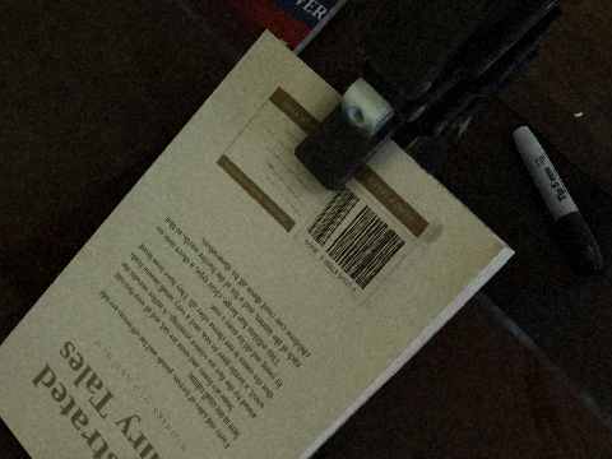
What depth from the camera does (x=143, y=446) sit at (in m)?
0.31

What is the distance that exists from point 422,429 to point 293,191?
136 millimetres

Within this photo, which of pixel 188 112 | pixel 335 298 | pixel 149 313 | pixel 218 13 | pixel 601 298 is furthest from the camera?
pixel 218 13

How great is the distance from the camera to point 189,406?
1.011ft

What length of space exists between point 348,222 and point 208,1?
46.5 cm

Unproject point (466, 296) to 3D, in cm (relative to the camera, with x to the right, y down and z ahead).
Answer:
(6.0, 2.5, 29.6)

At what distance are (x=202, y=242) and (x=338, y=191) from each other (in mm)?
60

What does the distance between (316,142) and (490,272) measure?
81 millimetres

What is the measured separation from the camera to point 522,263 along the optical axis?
2.156ft

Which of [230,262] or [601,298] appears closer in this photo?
[230,262]

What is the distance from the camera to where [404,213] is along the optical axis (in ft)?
0.94

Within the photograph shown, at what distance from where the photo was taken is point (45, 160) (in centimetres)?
40.3

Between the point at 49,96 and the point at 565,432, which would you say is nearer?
the point at 565,432

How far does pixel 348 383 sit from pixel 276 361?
3.0 centimetres

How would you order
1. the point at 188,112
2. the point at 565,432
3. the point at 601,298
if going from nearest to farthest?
the point at 565,432 → the point at 188,112 → the point at 601,298

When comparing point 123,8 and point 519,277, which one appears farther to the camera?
point 519,277

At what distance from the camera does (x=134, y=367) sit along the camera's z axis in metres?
0.32

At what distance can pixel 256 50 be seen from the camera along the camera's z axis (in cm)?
30.9

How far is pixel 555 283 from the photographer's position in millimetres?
652

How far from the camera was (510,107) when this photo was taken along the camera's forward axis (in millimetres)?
704

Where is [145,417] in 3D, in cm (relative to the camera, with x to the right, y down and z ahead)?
(-6.4, 7.6, 31.4)

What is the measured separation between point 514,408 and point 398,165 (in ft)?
0.48

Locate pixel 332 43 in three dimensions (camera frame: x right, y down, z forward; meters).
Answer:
(0.024, -0.170, 0.722)
